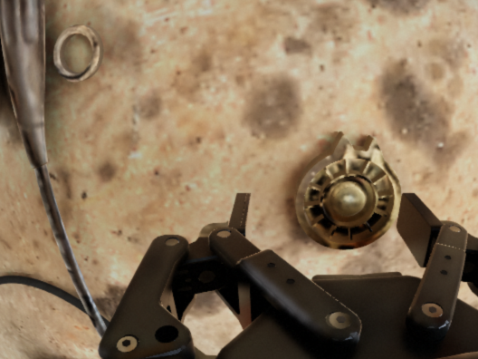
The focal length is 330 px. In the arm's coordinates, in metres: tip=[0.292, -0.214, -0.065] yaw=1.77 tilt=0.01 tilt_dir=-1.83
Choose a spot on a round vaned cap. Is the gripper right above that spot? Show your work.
Round vaned cap: pixel (351, 207)
Spot straight below the gripper: (319, 182)
Error right in the image ≈ 0.020 m
Error up in the image ≈ -0.013 m
Image right, in the arm's axes = (cos(yaw), sin(yaw)) = (cos(1.77), sin(1.77)) = (-0.198, 0.980)
Image up, in the arm's axes = (-sin(yaw), cos(yaw)) = (-0.980, -0.198)
Move = error right × image right + error up × image up = 0.020 × (-0.198, 0.980) + (-0.013) × (-0.980, -0.198) = (0.009, 0.022) m
Goal = tip + move = (0.292, -0.214) + (0.009, 0.022) = (0.301, -0.192) m
Distance to move = √(0.009² + 0.022²) = 0.024 m
Lined up (within 0.02 m)? 0.024 ≥ 0.02, so no
